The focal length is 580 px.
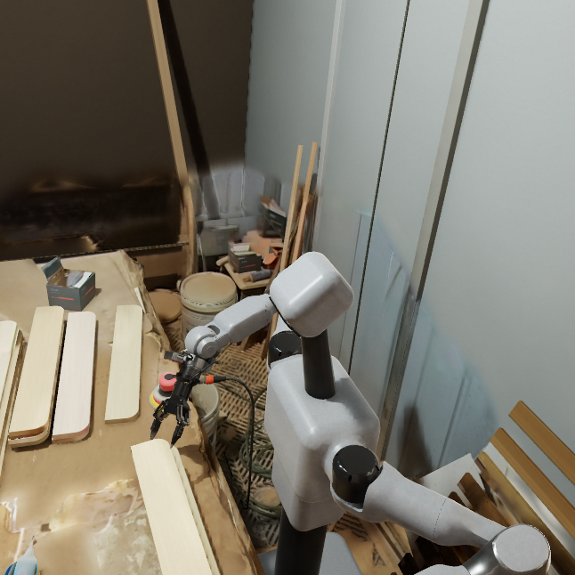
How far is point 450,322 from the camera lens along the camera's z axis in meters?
2.12

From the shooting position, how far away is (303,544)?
5.249 feet

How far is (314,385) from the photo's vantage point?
4.443ft

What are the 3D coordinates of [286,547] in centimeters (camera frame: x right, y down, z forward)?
(-0.1, 69.6, 163.7)

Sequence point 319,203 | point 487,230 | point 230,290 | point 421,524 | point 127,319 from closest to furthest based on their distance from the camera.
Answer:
point 421,524 < point 487,230 < point 127,319 < point 319,203 < point 230,290

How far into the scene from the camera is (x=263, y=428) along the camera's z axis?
2.89 m

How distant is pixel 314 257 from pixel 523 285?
826mm

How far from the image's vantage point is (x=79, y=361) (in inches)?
79.11

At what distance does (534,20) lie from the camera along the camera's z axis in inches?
60.81

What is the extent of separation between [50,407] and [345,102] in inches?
70.49

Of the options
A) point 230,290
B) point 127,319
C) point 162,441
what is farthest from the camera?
point 230,290

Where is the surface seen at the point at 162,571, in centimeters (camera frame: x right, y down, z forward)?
(-27.4, 62.3, 135.8)

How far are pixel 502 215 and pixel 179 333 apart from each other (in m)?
2.19

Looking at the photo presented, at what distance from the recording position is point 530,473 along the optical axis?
173.8 cm

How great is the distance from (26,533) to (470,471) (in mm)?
1375

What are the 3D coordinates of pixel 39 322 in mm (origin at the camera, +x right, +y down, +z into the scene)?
(-874, 118, 2107)

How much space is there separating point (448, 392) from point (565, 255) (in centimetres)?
80.5

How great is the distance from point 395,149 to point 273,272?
1.15 meters

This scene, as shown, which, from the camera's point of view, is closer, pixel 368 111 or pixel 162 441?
pixel 162 441

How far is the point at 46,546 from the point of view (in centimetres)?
149.9

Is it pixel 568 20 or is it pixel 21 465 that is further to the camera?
pixel 21 465

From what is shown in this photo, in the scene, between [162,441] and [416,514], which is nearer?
[416,514]

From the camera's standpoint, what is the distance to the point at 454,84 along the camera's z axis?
73.11 inches
